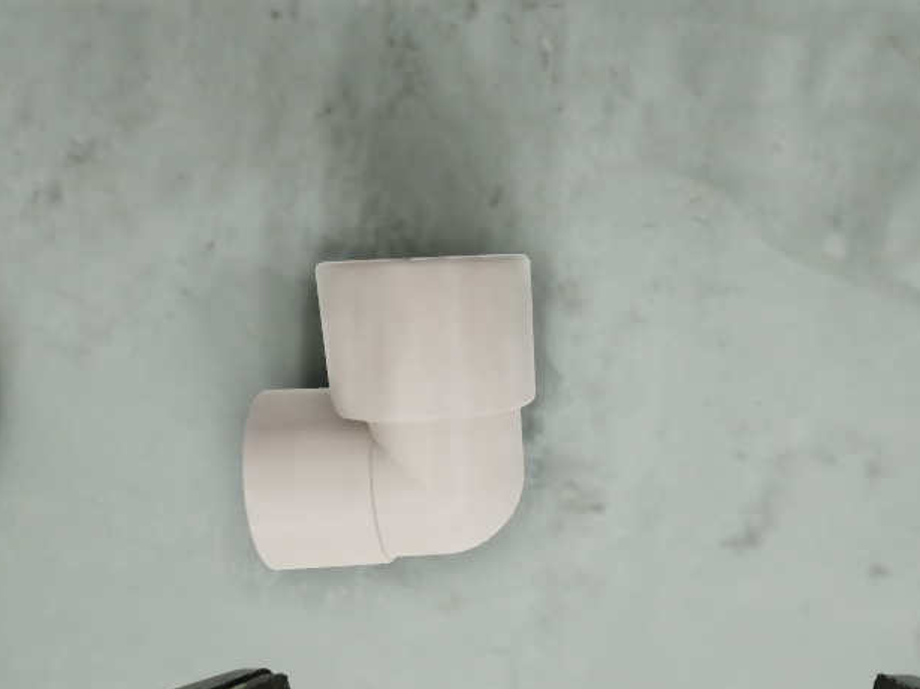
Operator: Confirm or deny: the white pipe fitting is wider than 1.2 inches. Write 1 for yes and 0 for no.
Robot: 1
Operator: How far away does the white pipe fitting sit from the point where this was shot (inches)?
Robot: 6.2
